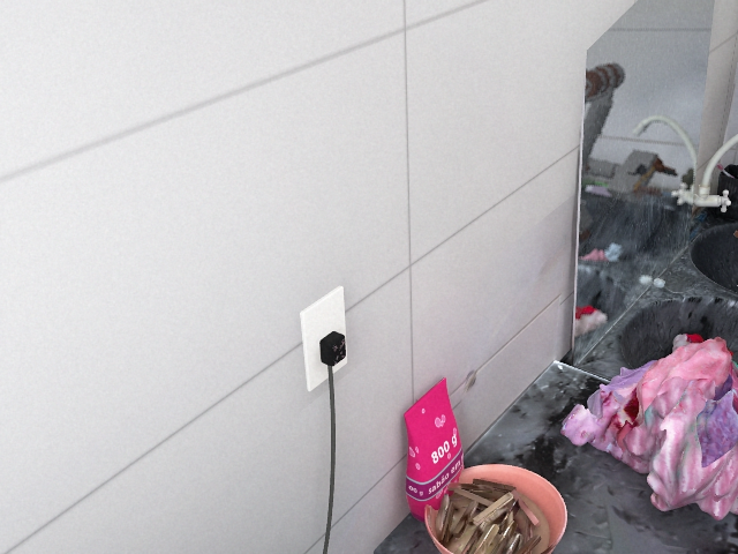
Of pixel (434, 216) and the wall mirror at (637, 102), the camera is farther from the wall mirror at (637, 102).
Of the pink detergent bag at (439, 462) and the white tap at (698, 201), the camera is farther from the white tap.
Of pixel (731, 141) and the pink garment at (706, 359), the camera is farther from pixel (731, 141).
